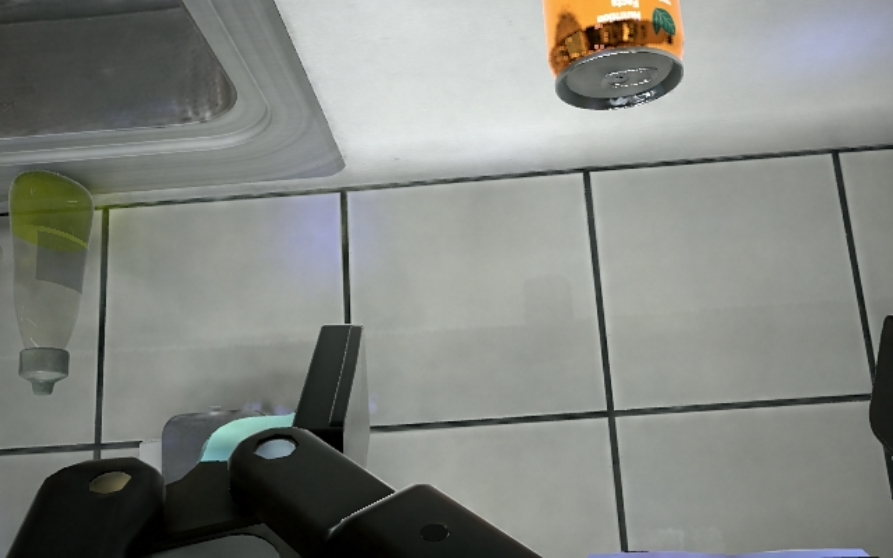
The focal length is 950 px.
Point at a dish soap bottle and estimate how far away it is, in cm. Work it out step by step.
Location: (56, 264)
Edges: (51, 171), (51, 347)
Apparent size = 347 - 171 = 176 px
Real size ~ 13.0 cm
Depth = focal length * real size / apparent size = 950 * 13.0 / 176 = 70.2 cm
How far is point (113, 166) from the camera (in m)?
0.716
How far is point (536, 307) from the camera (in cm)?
75.7
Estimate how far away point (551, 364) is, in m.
0.745
